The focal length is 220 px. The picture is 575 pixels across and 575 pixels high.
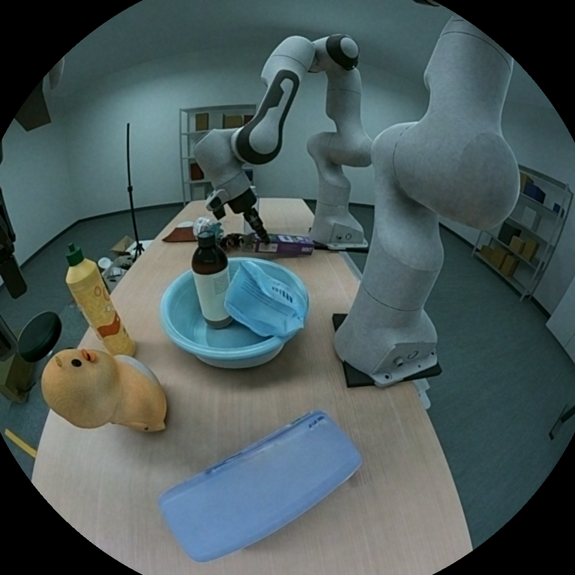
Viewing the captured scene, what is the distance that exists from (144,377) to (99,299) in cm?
15.0

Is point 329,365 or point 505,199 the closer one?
point 505,199

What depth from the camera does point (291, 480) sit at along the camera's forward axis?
13.9 cm

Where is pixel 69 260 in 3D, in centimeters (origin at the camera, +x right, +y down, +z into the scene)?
(-31.7, -3.9, 20.9)

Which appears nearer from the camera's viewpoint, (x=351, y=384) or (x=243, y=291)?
(x=243, y=291)

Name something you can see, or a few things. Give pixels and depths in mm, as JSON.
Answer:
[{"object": "blue container", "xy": [198, 516], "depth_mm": 101}, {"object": "light blue wet wipes pack", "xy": [259, 304], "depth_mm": 286}, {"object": "stool", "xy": [42, 334], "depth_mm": 577}, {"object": "yellow toy", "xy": [125, 397], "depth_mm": 183}, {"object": "purple box", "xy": [276, 245], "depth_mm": 642}, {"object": "yellow cleaner bottle", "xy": [87, 277], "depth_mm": 230}]

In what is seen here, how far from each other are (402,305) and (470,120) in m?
0.238

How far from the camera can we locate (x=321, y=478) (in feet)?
0.463

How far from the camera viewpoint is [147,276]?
0.561 m

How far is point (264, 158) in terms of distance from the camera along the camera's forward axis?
41.2 centimetres

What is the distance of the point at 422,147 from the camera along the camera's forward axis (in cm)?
15.0

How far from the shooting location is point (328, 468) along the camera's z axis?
149mm

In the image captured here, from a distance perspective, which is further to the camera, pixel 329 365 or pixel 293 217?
pixel 293 217

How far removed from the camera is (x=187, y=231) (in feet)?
2.657

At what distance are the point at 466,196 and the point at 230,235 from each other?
26.43 inches

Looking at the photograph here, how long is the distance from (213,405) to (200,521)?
206 millimetres

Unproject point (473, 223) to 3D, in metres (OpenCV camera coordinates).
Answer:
(0.164, -0.056, 0.141)

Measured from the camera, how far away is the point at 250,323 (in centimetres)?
31.2
